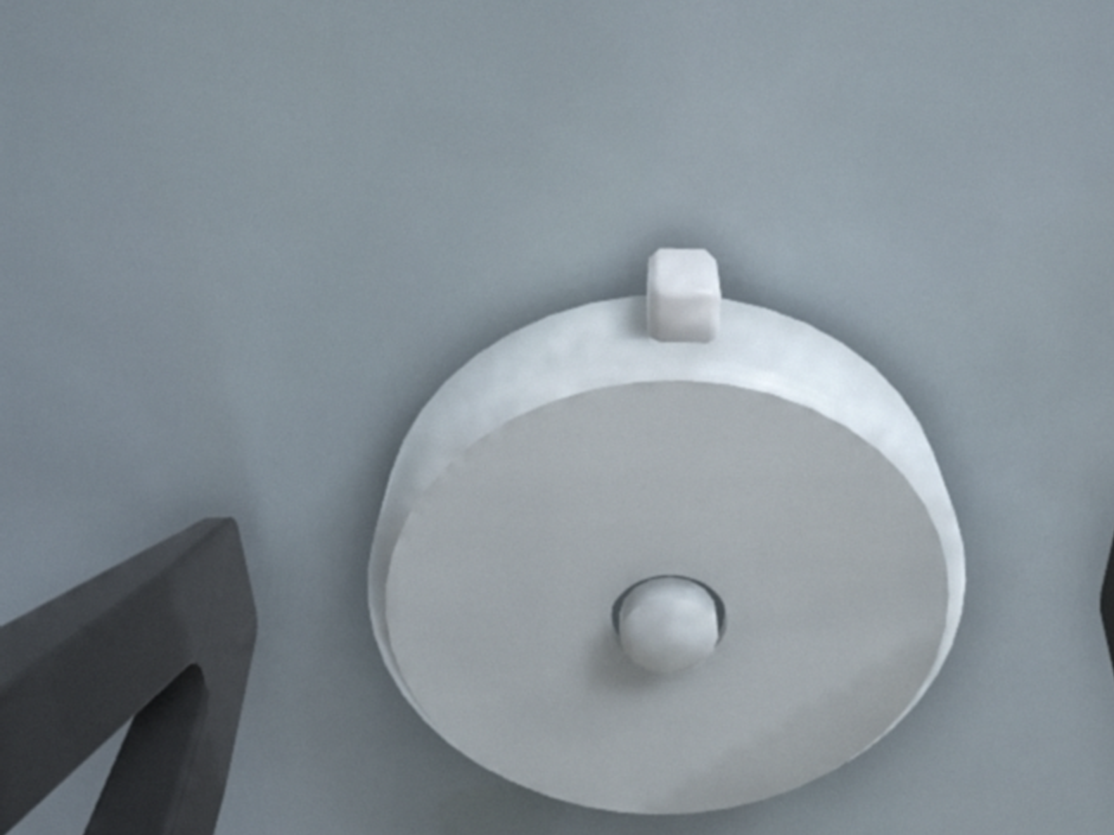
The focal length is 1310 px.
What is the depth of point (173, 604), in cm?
10.9
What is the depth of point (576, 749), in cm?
13.3
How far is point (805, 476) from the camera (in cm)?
11.6
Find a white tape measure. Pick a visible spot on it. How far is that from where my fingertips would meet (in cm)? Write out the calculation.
Where the fingertips would meet: pixel (676, 557), depth: about 12.8 cm
White tape measure: pixel (680, 415), depth: about 11.2 cm
Forward = object depth - fingertip depth = 11.2 - 12.8 = -1.6 cm
Right of the fingertips: about 0.0 cm
Down from the fingertips: about -1.4 cm
Distance = sqrt(forward^2 + right^2 + down^2) = sqrt((-1.6)^2 + 0.0^2 + (-1.4)^2) = 2.1 cm
